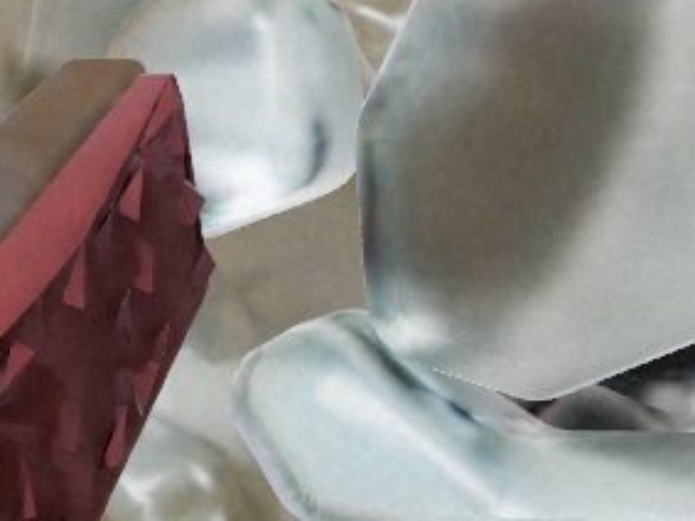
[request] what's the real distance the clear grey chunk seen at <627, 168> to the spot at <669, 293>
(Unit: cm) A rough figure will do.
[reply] about 1 centimeter
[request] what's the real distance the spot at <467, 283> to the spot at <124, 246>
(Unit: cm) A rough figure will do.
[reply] about 3 centimeters
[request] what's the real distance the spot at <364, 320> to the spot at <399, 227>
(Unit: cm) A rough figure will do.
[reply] about 2 centimeters
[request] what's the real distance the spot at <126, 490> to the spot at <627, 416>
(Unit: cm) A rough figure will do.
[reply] about 7 centimeters
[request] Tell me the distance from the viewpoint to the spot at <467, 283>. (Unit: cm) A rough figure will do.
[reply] about 8 centimeters
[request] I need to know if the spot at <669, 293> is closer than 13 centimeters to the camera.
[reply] yes
